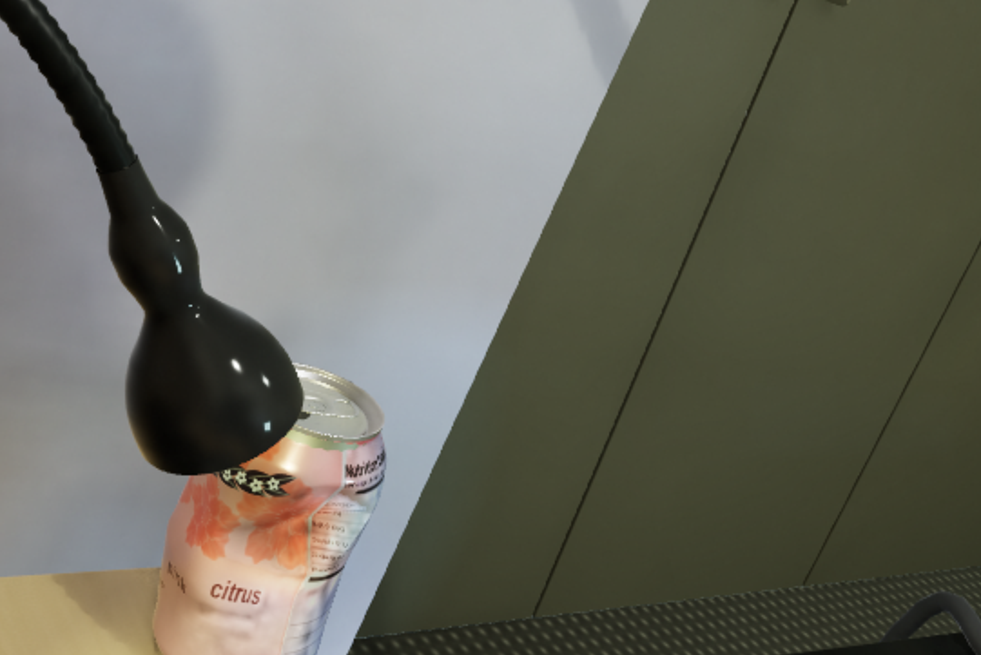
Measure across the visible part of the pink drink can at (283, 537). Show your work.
Real span ≈ 6.8 cm
Edges: (179, 496), (346, 562)
Apparent span = sqrt((346 - 179)^2 + (562 - 496)^2) = 180 px
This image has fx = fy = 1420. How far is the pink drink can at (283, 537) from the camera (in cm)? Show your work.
Depth = focal length * real span / apparent span = 1420 * 6.8 / 180 = 53.6 cm
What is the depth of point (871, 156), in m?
1.927
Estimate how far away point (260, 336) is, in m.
0.261
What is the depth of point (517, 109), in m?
1.053
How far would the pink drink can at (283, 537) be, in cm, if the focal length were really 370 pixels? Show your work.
Depth = focal length * real span / apparent span = 370 * 6.8 / 180 = 14.0 cm
